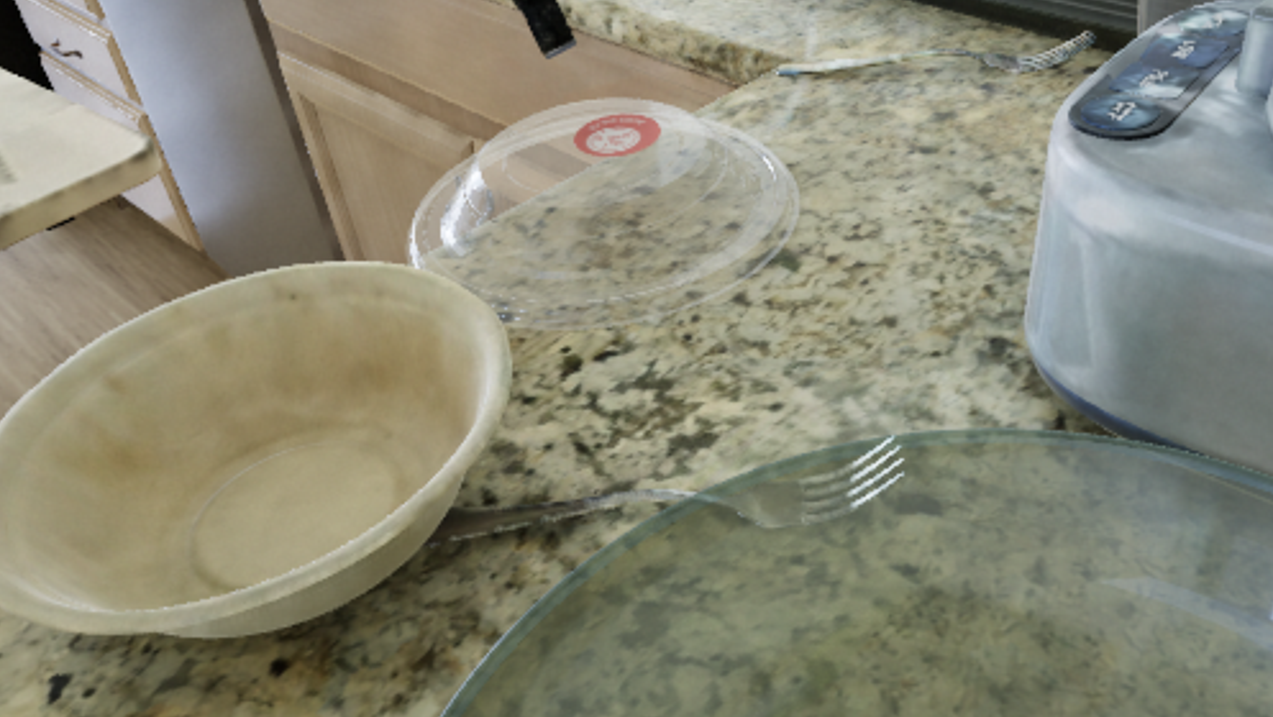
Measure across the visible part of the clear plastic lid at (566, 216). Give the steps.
Real size ≈ 21.9 cm
Opposite edges: (407, 234), (798, 191)
Apparent size = √((798 - 407)² + (234 - 191)²) = 393 px
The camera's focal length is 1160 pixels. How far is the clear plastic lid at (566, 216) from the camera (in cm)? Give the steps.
Distance from the camera = focal length × real size / apparent size = 1160 × 21.9 / 393 = 64.6 cm
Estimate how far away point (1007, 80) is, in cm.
75.5
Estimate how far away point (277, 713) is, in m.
0.409
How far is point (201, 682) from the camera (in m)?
0.422
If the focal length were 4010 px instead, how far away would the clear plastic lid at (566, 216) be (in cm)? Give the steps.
Distance from the camera = focal length × real size / apparent size = 4010 × 21.9 / 393 = 223.5 cm
